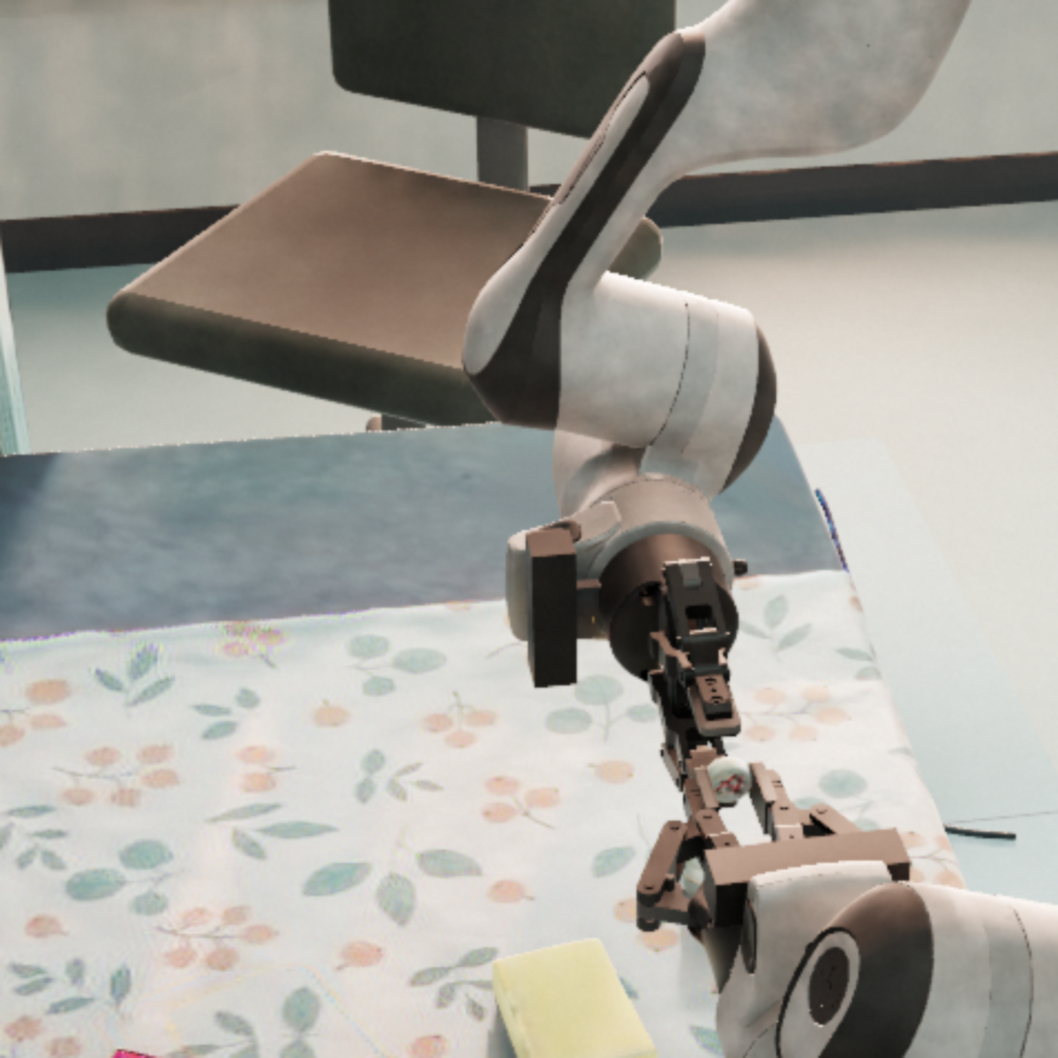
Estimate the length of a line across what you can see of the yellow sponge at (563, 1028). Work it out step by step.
Real size: about 6.9 cm
Opposite edges: (512, 1047), (632, 1004)
Size in pixels = sqrt((632 - 512)^2 + (1047 - 1004)^2) = 127 px
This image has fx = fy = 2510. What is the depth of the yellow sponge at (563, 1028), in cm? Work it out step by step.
Depth = focal length * real size / size in pixels = 2510 * 6.9 / 127 = 136.4 cm
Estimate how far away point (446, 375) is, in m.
2.558
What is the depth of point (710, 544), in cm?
144.4
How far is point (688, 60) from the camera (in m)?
1.330
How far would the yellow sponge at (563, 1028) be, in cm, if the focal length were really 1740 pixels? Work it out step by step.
Depth = focal length * real size / size in pixels = 1740 * 6.9 / 127 = 94.5 cm
